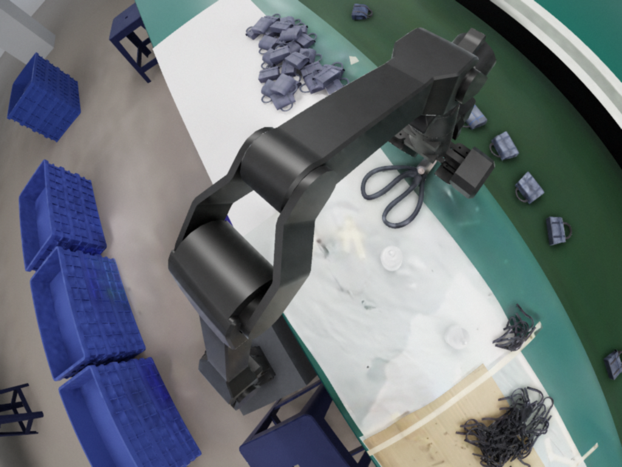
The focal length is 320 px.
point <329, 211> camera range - 53.3 cm.
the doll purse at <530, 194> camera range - 43.4 cm.
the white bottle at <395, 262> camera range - 42.2 cm.
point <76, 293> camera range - 119.8 cm.
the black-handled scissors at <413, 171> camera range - 49.6 cm.
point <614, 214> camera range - 39.2 cm.
